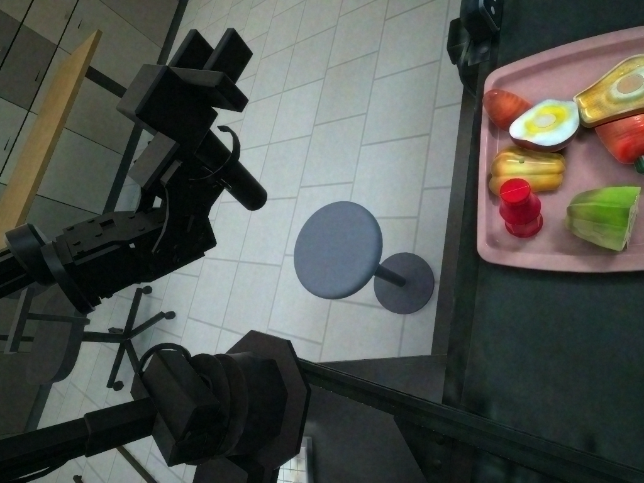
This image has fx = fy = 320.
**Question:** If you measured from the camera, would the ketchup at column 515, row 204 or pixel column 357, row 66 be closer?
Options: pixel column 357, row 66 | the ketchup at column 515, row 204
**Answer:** the ketchup at column 515, row 204

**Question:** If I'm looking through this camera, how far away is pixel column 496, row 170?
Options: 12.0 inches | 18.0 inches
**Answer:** 12.0 inches

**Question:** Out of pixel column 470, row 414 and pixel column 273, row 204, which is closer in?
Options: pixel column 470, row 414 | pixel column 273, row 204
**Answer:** pixel column 470, row 414

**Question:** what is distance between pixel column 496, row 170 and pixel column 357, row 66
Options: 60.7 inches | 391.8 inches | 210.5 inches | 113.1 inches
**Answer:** 60.7 inches

